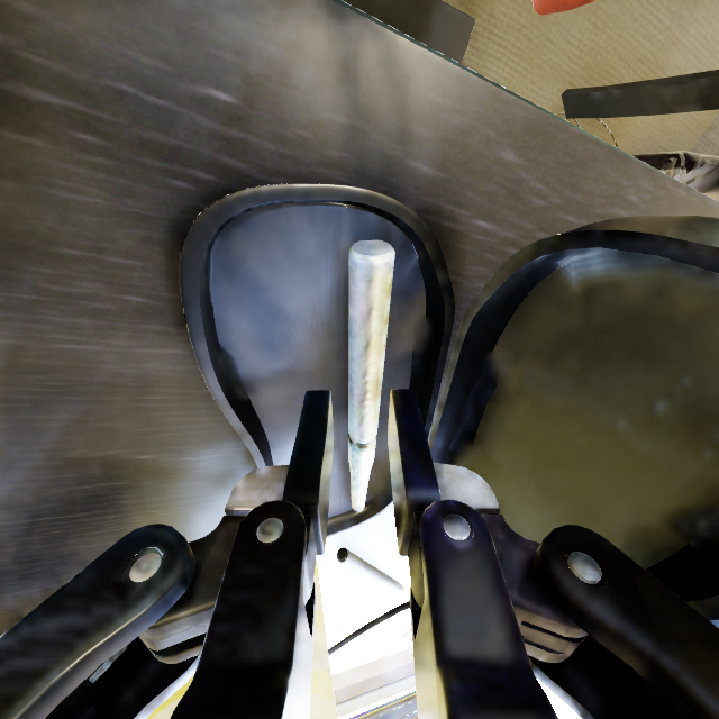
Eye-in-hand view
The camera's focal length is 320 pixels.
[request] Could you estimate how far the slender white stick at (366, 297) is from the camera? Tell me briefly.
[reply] In this image, the depth of the slender white stick at (366, 297) is roughly 7.9 centimeters.
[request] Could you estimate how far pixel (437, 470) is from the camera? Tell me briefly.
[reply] In this image, the depth of pixel (437, 470) is roughly 7.1 centimeters.
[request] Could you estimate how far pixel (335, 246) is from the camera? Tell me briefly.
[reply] In this image, the depth of pixel (335, 246) is roughly 7.9 centimeters.
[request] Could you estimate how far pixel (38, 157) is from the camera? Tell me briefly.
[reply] In this image, the depth of pixel (38, 157) is roughly 6.3 centimeters.
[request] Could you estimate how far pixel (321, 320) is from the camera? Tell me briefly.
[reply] In this image, the depth of pixel (321, 320) is roughly 10.0 centimeters.
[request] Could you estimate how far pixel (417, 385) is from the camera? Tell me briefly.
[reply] In this image, the depth of pixel (417, 385) is roughly 12.4 centimeters.
